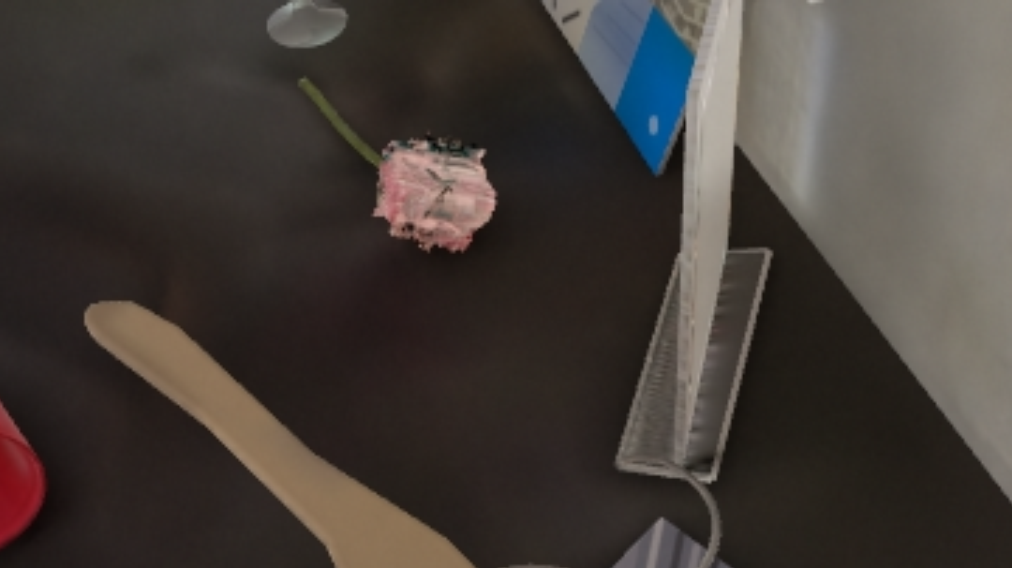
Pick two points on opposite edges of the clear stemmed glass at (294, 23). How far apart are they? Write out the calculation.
Physical size ≈ 5.3 cm
Edge pixels: (267, 23), (345, 23)
Apparent size = 345 - 267 = 78 px
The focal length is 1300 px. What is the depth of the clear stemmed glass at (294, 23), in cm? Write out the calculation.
Depth = focal length × physical size / apparent size = 1300 × 5.3 / 78 = 88.3 cm
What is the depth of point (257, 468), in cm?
50.4
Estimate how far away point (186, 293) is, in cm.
71.5
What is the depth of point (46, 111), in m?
0.83
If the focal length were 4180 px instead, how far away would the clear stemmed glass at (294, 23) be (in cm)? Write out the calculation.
Depth = focal length × physical size / apparent size = 4180 × 5.3 / 78 = 284.0 cm
